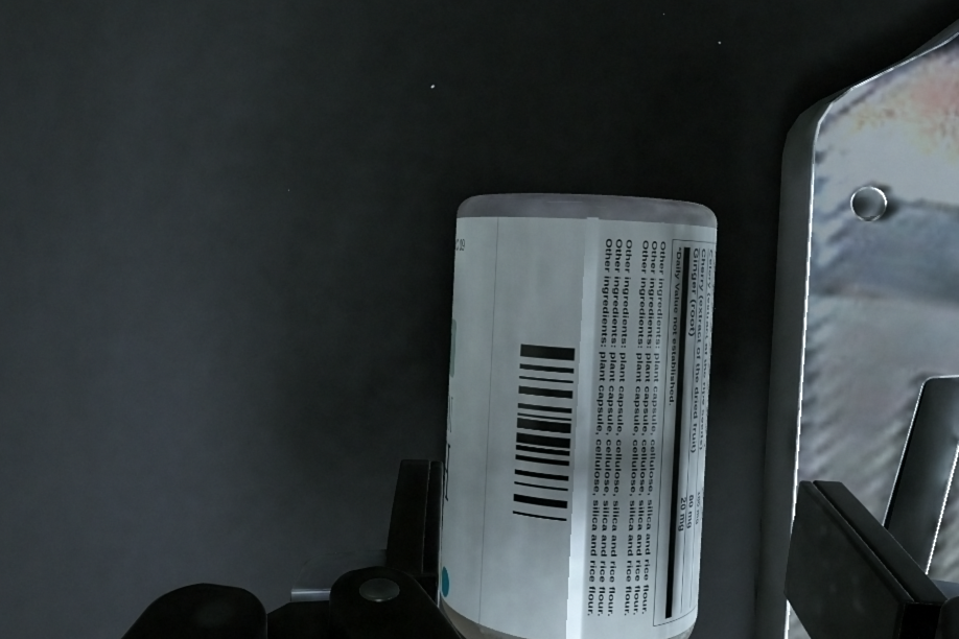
the spot at pixel 931,420 fingertip range:
88 millimetres
the spot at pixel 43,50 from fingertips, gripper axes:
119 millimetres to the left, 76 millimetres up and 67 millimetres forward
